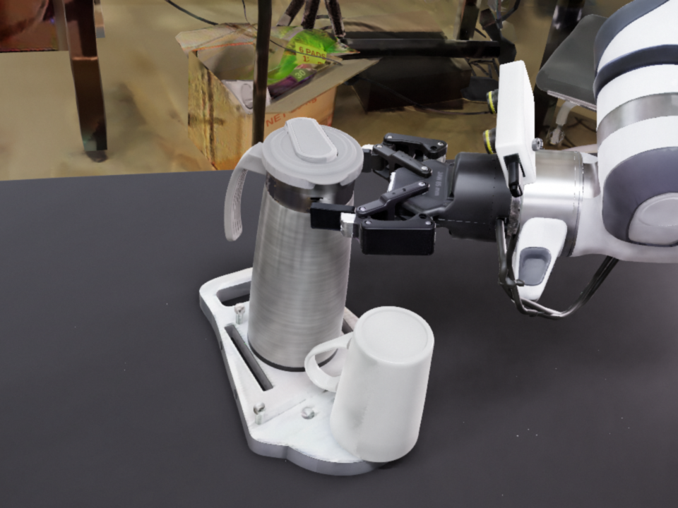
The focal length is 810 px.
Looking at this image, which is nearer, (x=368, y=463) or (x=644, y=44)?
(x=644, y=44)

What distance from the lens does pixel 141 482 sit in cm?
72.1

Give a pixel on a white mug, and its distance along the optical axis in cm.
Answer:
[375,434], 71.5 cm

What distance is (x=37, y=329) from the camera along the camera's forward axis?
84.5cm

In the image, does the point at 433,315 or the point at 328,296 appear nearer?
the point at 328,296

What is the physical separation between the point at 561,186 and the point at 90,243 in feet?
1.857

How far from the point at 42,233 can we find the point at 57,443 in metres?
0.307

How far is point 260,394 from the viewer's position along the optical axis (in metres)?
0.785

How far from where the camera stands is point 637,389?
872 mm

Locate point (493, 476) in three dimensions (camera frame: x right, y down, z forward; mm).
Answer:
(146, 211, 766)

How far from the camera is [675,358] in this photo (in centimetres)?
91.4

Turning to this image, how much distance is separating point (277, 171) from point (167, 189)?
0.415m

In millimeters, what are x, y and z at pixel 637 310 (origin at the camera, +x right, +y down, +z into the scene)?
(357, 67, 969)

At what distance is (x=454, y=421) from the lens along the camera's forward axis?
2.662ft

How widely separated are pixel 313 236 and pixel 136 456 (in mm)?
261

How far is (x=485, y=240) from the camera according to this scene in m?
0.684

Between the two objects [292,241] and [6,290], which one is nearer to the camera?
[292,241]

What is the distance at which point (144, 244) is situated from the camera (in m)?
0.964

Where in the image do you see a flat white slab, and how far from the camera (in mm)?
(301,422), 765 mm
